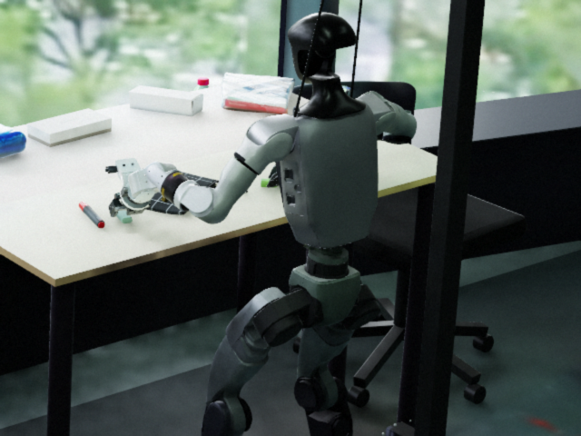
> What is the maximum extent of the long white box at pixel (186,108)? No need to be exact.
About 0.2 m.
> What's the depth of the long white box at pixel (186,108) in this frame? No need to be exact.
It's roughly 4.9 m from the lens.
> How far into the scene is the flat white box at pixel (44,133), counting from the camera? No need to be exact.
Looks like 4.7 m.
